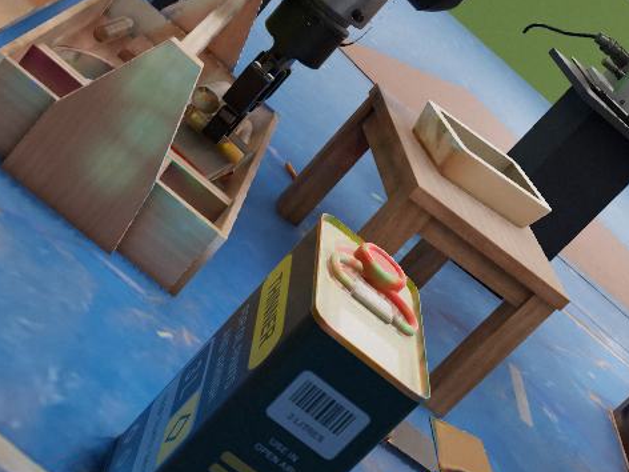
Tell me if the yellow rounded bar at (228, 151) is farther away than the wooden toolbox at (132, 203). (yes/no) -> yes
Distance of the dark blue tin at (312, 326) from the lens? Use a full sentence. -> The range from the camera to the dark blue tin at (312, 326) is 0.668m.
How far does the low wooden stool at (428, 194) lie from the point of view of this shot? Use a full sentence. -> Along the camera's viewing axis, the low wooden stool at (428, 194) is 1.222m out.
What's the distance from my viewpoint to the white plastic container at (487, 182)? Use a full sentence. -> From the lens, the white plastic container at (487, 182) is about 1.333m away.
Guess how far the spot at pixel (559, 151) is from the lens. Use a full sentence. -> From the lens, the spot at pixel (559, 151) is about 1.832m away.
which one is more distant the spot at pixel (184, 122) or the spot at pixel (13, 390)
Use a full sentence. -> Depth comparison of the spot at pixel (184, 122) and the spot at pixel (13, 390): the farther is the spot at pixel (184, 122).
